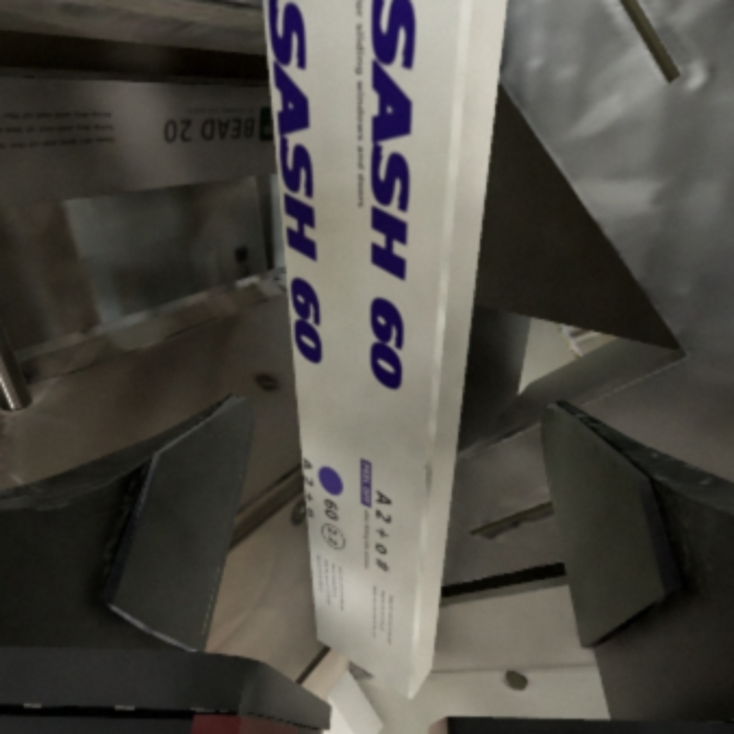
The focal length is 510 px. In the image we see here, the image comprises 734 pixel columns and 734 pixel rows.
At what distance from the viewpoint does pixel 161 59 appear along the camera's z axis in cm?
27.3

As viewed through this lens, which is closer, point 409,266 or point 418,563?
point 409,266

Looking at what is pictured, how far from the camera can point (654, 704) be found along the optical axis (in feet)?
0.278

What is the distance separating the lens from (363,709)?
0.309 metres

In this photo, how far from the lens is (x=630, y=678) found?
0.094m

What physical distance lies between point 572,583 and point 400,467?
2.59 inches

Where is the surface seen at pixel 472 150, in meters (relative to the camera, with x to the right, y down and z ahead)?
(0.026, -0.051, 0.128)

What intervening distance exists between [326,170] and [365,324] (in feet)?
0.139

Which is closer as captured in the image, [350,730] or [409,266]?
[409,266]

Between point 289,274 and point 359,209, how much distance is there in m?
0.035

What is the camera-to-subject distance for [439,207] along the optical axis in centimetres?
12.8

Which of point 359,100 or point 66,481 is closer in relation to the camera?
point 66,481

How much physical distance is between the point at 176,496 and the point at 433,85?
10.4cm

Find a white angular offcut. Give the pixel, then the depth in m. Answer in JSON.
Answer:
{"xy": [346, 732], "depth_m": 0.304}

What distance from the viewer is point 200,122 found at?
0.278 meters

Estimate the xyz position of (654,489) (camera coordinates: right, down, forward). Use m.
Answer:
(0.050, 0.021, 0.085)

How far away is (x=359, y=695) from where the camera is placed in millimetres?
310

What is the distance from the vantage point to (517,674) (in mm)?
224
